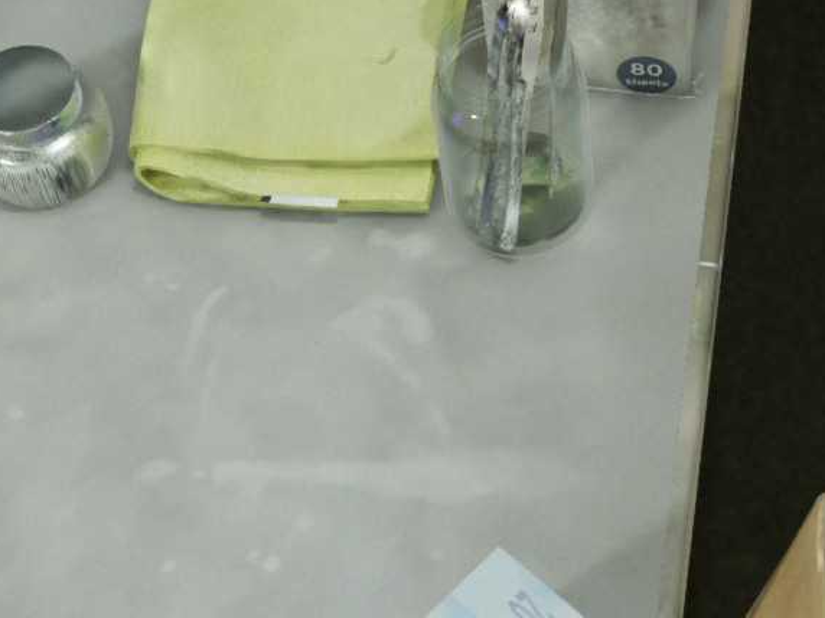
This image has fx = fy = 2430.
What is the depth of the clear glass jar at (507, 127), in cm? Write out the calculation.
Physical span ≈ 8.3 cm
Opposite edges: (432, 133), (592, 122)
Span in the image = √((592 − 432)² + (133 − 122)²) = 160 px
Depth = focal length × physical span ÷ span in the image = 2430 × 8.3 ÷ 160 = 126.1 cm
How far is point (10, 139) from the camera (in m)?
1.314
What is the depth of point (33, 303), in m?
1.322
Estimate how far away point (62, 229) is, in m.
1.348
